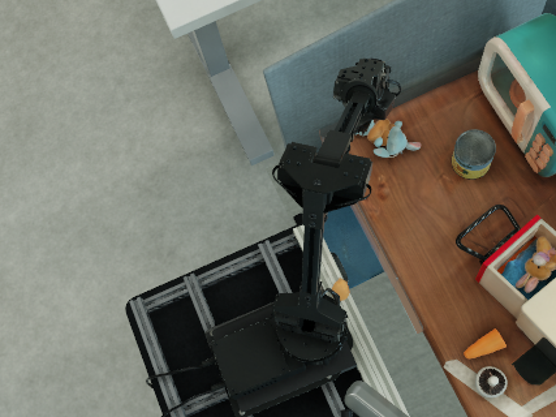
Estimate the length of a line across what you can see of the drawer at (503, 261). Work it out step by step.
Real span ≈ 13.6 cm
Endpoints: (480, 284), (544, 221)
Apparent span = √((544 - 480)² + (284 - 221)²) = 90 px
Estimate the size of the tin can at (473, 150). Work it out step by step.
Real span ≈ 8.2 cm
Endpoints: (464, 178), (481, 130)
Apparent span = √((481 - 464)² + (178 - 130)²) = 51 px
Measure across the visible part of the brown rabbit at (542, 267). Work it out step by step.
Real span ≈ 7.0 cm
Endpoints: (531, 290), (553, 247)
Apparent span = √((553 - 531)² + (290 - 247)²) = 48 px
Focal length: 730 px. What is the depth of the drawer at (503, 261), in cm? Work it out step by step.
Distance = focal length · real span / apparent span = 730 · 13.6 / 90 = 110.3 cm
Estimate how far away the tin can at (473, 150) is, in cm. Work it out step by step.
Distance = focal length · real span / apparent span = 730 · 8.2 / 51 = 117.4 cm
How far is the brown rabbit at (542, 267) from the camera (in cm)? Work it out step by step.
Distance = focal length · real span / apparent span = 730 · 7.0 / 48 = 106.5 cm
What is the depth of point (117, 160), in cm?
204.6
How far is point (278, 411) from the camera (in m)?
1.139
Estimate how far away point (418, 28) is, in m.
1.211
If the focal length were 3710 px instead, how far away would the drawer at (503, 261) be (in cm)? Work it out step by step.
Distance = focal length · real span / apparent span = 3710 · 13.6 / 90 = 560.6 cm
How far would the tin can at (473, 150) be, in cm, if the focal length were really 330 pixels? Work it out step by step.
Distance = focal length · real span / apparent span = 330 · 8.2 / 51 = 53.1 cm
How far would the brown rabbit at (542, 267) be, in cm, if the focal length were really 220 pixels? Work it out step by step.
Distance = focal length · real span / apparent span = 220 · 7.0 / 48 = 32.1 cm
